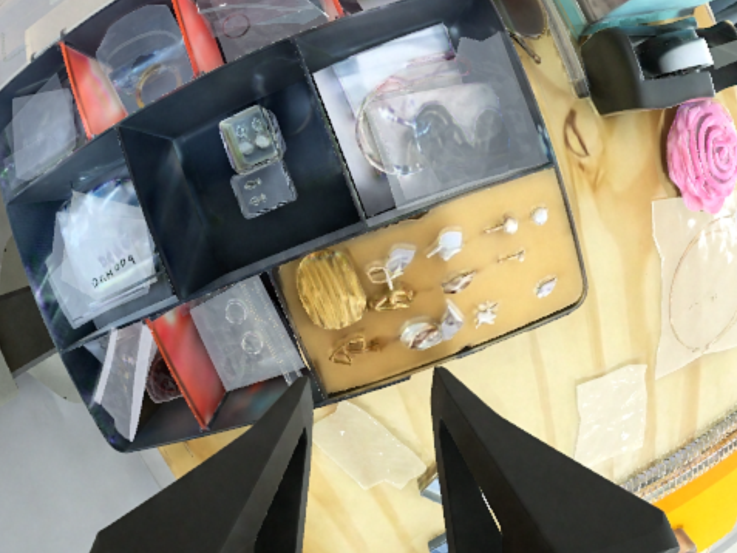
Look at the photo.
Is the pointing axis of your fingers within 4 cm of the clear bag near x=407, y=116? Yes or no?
No.

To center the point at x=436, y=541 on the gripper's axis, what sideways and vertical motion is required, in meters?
Right 0.048 m / down 0.171 m.

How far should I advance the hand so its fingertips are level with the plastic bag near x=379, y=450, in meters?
About 0.049 m.

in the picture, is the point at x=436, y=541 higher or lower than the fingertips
Lower.

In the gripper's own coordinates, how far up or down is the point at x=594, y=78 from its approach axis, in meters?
Up 0.096 m.

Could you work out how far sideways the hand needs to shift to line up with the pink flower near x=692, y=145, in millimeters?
Right 175 mm.

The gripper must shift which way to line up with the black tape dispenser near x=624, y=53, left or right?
Right.

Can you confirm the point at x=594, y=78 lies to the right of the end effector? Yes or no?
Yes.

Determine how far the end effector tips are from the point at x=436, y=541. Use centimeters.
About 18.0 cm.

